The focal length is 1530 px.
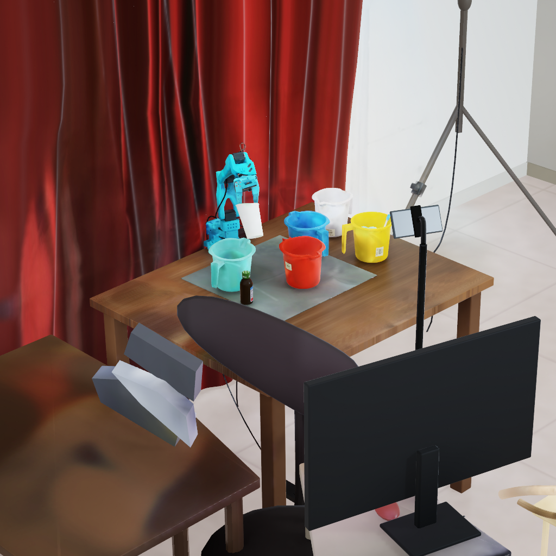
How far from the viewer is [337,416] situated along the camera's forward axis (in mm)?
3157

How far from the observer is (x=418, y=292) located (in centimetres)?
393.5

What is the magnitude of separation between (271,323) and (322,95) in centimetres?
169.2

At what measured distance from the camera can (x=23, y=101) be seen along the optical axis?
4.265 metres

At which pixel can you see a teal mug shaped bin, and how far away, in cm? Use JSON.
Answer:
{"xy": [227, 273], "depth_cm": 427.0}

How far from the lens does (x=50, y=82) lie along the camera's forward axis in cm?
432.4

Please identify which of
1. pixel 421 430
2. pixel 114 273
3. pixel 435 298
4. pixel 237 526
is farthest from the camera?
pixel 114 273

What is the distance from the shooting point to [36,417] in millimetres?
3804

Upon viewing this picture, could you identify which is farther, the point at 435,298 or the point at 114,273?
the point at 114,273

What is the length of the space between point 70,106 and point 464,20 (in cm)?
153.4

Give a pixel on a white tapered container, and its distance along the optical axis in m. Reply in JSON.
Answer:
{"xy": [250, 223], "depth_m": 4.232}

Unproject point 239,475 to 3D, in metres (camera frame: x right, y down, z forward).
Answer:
(-0.091, 0.461, 3.564)

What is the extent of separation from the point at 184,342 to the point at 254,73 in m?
1.192

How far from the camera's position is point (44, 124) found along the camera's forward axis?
4363 mm

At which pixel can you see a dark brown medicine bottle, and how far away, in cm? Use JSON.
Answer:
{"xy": [245, 291], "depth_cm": 421.9}

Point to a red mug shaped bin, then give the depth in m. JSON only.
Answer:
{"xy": [300, 264], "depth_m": 4.274}

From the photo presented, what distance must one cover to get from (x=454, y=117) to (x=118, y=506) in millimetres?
2409

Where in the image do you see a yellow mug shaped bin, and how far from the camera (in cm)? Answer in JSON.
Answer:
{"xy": [367, 241], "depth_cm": 443.2}

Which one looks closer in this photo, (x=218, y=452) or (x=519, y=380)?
(x=519, y=380)

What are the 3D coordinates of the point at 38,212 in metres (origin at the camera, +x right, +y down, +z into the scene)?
(-0.698, -0.192, 4.453)

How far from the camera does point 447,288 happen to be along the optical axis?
14.185ft

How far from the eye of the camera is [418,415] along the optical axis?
3.265m
